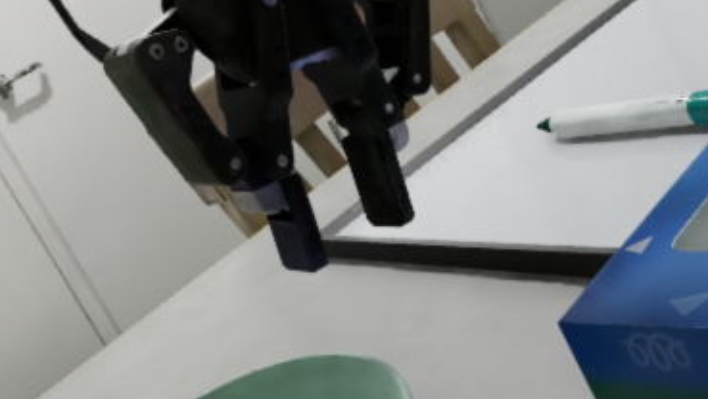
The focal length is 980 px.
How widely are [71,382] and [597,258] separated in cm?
41.8

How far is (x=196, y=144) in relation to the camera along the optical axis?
0.32m

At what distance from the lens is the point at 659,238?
1.057ft

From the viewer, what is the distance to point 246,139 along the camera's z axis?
1.188 feet

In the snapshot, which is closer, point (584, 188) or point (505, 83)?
point (584, 188)

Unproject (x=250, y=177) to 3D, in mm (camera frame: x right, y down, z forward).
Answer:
(-37, -8, 343)

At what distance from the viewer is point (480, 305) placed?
54.4 centimetres

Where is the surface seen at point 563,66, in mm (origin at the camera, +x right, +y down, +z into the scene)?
(167, -109, 815)

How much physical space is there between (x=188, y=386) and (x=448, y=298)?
0.586ft

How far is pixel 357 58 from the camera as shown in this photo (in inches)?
14.17

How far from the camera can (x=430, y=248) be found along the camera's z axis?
0.61 metres

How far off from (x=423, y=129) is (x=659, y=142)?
326mm

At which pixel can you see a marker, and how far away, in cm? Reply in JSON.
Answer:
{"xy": [582, 125], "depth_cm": 64.3}

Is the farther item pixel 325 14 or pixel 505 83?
pixel 505 83

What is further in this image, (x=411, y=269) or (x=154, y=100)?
(x=411, y=269)

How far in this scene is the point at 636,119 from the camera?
2.001ft

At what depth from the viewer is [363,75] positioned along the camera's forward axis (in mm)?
367

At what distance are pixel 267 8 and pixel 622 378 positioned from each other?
6.39 inches
